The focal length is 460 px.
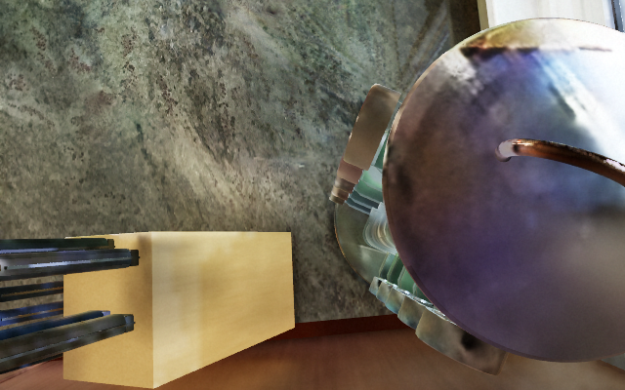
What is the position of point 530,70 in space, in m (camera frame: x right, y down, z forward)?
(0.103, -0.059, 0.215)

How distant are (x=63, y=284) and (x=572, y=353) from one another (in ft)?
1.13

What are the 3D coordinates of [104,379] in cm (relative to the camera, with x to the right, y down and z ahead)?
(-15.1, 13.4, 33.1)

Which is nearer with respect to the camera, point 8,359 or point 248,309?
point 8,359

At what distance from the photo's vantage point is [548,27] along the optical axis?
21.9cm

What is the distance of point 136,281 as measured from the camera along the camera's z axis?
12.83 inches

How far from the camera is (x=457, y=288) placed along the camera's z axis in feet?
0.68

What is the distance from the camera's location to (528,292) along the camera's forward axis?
20.4cm

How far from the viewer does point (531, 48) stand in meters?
0.22

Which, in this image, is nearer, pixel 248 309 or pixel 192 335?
pixel 192 335

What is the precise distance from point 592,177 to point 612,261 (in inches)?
1.51

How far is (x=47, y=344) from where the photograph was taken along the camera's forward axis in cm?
25.5

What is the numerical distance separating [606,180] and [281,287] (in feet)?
1.15

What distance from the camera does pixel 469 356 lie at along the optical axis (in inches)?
8.69

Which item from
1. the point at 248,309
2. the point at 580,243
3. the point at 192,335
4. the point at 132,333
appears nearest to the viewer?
the point at 580,243

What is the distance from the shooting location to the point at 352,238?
20.49 inches

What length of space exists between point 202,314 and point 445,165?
0.24 meters
